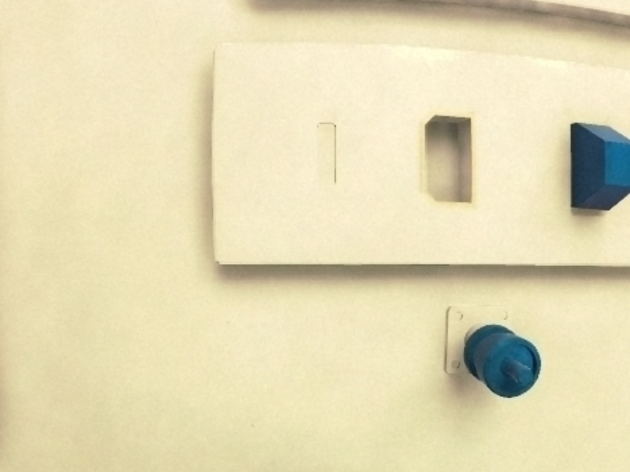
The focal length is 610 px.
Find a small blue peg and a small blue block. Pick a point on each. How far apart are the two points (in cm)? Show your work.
Small blue peg: pixel (513, 363), depth: about 12.2 cm
Small blue block: pixel (606, 167), depth: about 11.8 cm
Gap in the image plane: about 4.7 cm
Depth gap = 12.2 - 11.8 = 0.4 cm
Distance = sqrt(gap in the image plane^2 + depth gap^2) = sqrt(4.7^2 + 0.4^2) = 4.7 cm
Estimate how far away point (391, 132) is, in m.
0.134
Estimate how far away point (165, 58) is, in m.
0.139
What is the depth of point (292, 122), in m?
0.133
